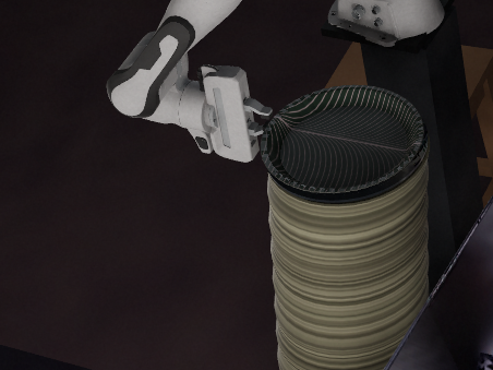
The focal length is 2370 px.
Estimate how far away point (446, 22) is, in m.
4.523
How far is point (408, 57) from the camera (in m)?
4.490
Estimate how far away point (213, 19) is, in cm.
409.8
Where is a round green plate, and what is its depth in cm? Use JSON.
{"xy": [320, 136], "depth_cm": 426.7}
